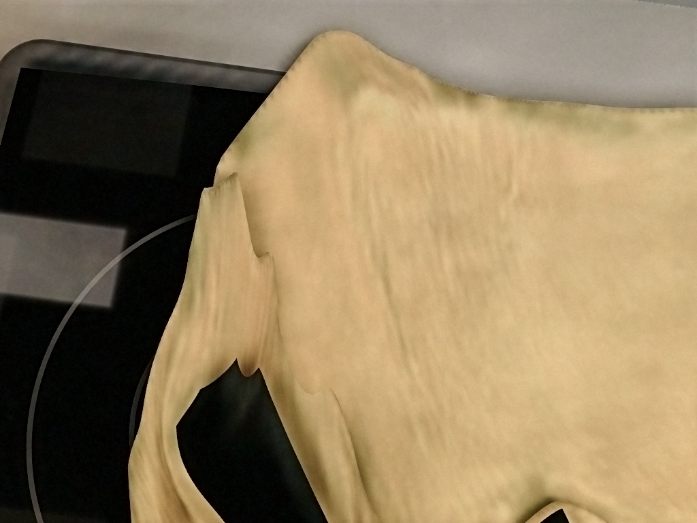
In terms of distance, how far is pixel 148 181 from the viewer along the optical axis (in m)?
0.19

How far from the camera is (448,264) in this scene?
0.18 metres

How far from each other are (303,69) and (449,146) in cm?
4.3

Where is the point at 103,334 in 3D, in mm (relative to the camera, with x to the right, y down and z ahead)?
(-59, 17, 180)

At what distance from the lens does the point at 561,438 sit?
17.3cm

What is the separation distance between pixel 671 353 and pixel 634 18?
0.10 meters

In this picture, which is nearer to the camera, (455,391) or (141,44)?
(455,391)

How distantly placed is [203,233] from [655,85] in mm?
128

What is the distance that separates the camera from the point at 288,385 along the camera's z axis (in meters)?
0.17

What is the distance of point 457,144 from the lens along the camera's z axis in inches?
7.14

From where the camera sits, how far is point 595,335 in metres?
0.18

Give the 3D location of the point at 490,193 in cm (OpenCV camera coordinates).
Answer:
(3.4, -1.7, 18.1)

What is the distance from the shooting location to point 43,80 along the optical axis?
194 millimetres

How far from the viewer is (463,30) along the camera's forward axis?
0.21 metres

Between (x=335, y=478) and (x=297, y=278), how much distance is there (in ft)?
0.15

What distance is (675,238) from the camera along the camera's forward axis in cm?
18.1

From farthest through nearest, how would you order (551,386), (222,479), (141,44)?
(141,44), (551,386), (222,479)

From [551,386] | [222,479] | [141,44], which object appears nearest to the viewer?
[222,479]

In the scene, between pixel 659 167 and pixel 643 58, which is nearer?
pixel 659 167

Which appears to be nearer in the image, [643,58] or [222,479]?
[222,479]

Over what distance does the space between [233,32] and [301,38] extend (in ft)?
0.06

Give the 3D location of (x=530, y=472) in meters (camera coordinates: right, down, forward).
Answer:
(0.042, 0.048, 0.171)

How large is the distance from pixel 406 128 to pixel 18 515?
12.7 centimetres
